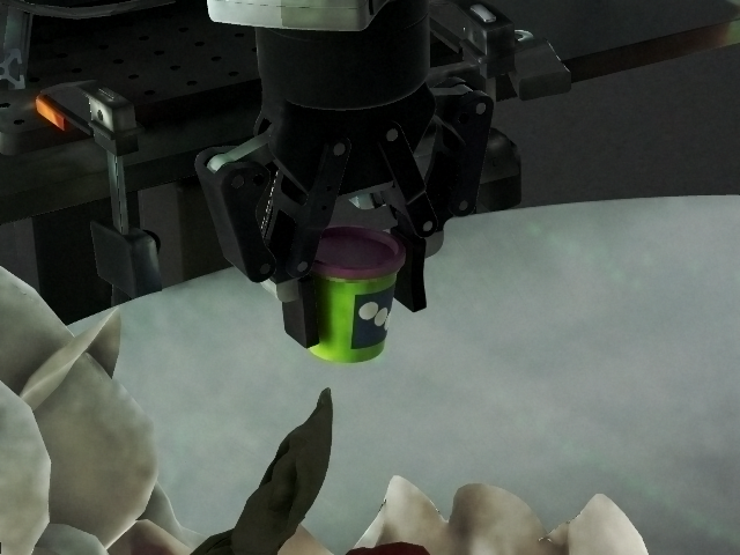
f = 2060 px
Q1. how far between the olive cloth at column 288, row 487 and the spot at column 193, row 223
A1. roughly 49.0 cm

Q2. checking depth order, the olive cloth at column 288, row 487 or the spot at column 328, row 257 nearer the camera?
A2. The nearer one is the olive cloth at column 288, row 487.

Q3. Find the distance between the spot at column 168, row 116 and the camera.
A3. Depth: 114.3 cm.

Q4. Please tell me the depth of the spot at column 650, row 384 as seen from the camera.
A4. 99.4 cm or so.

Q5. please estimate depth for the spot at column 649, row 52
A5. That's 122.3 cm.

